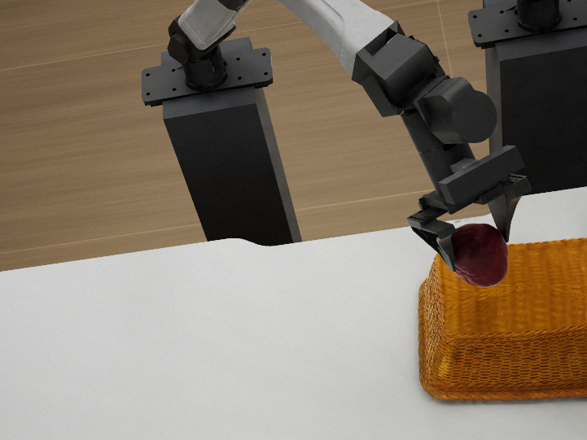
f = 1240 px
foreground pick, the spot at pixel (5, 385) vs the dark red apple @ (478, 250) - The dark red apple @ (478, 250)
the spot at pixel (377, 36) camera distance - 1.39 m
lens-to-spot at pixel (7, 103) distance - 3.16 m
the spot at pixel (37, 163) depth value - 3.02 m
